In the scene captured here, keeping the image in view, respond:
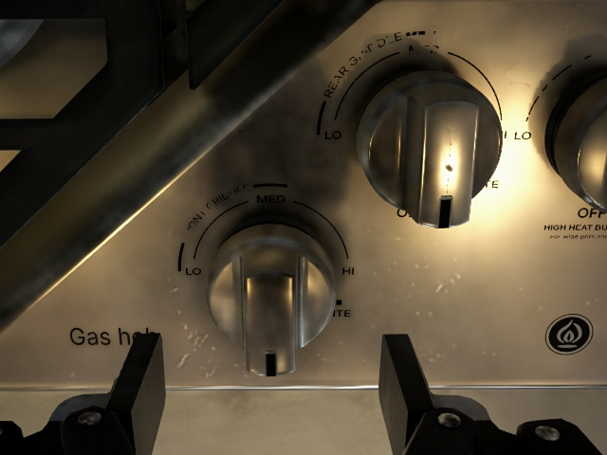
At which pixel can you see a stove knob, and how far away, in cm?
(281, 278), 20.6 cm

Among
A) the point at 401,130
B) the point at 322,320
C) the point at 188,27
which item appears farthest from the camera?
the point at 322,320

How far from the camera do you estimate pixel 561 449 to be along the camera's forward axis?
0.14 metres

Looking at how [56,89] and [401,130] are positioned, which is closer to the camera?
[401,130]

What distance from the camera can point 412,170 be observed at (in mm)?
203

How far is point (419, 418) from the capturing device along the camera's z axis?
154mm

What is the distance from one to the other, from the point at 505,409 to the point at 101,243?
0.555 ft

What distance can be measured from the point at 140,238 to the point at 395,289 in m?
0.09

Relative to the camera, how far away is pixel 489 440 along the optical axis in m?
0.15

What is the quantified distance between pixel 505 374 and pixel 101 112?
6.91 inches

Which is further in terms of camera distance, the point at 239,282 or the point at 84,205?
the point at 84,205

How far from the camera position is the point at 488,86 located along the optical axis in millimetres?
225

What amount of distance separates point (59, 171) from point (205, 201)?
56mm

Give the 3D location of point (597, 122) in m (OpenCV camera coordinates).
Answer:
(0.085, -0.030, 0.206)

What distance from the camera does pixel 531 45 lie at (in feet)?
0.72

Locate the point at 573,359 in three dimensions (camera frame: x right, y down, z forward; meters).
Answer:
(0.101, 0.049, 0.267)

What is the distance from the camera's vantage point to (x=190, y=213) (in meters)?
0.24

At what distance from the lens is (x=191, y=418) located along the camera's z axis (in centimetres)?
28.0
